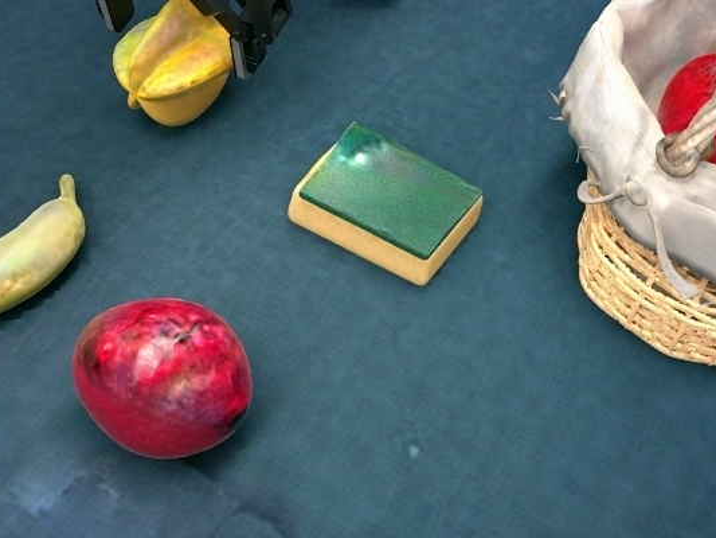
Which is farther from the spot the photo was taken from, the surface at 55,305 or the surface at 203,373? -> the surface at 55,305
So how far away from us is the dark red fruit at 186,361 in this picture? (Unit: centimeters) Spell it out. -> forty-four centimetres
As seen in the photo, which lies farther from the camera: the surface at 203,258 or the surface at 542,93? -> the surface at 542,93
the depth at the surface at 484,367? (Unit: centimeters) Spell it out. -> fifty-four centimetres
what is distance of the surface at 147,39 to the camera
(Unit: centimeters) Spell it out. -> fifty-nine centimetres
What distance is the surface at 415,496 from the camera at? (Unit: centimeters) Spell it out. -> forty-eight centimetres
